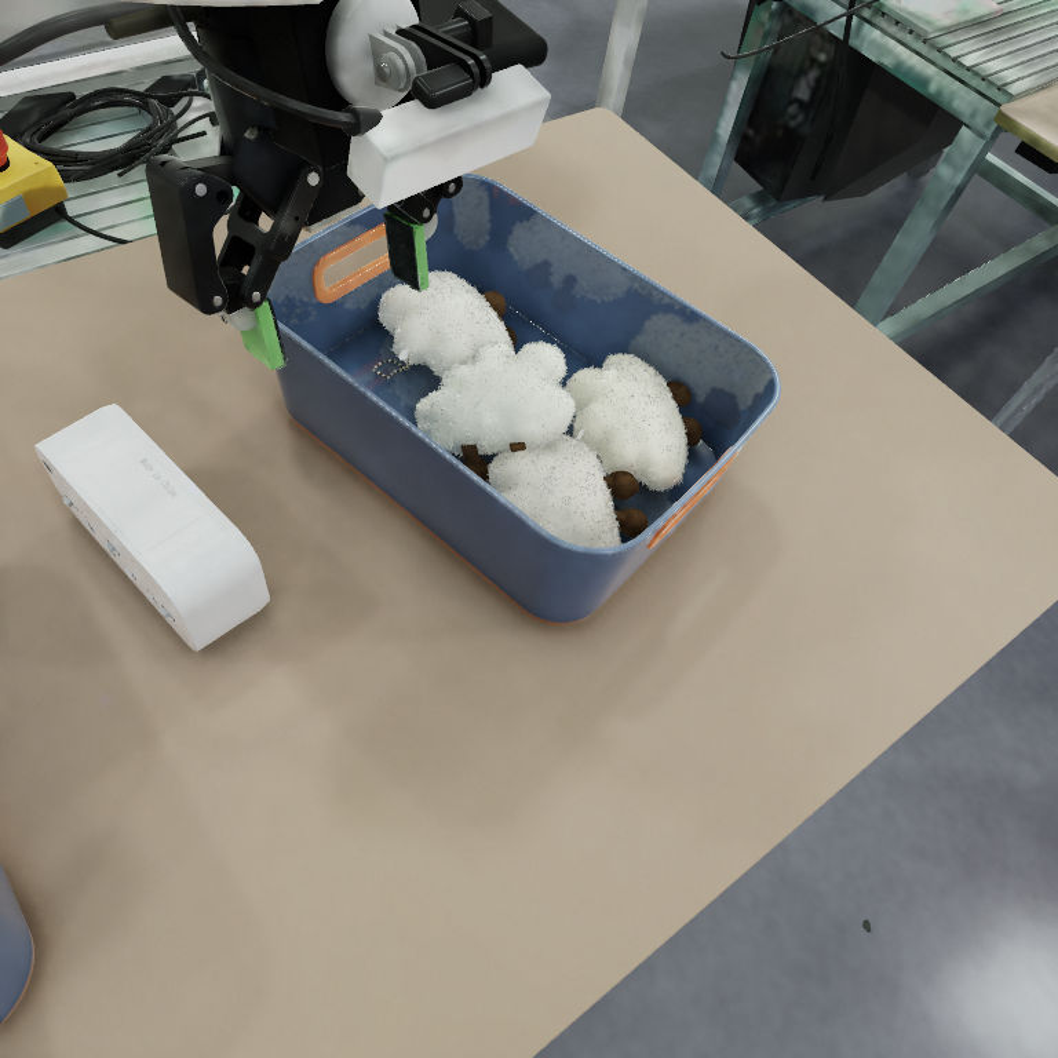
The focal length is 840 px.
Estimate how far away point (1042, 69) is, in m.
1.373
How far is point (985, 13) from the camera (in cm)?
143.2
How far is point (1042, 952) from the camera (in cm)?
129.1
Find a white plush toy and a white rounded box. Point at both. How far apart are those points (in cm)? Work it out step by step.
White plush toy: at (477, 390), depth ≈ 51.2 cm
White rounded box: at (167, 537), depth ≈ 41.6 cm
Offset in the image plane ≈ 17.2 cm
Depth offset = 51.2 − 41.6 = 9.6 cm
Straight-line distance = √(offset in the image plane² + depth offset²) = √(17.2² + 9.6²) = 19.7 cm
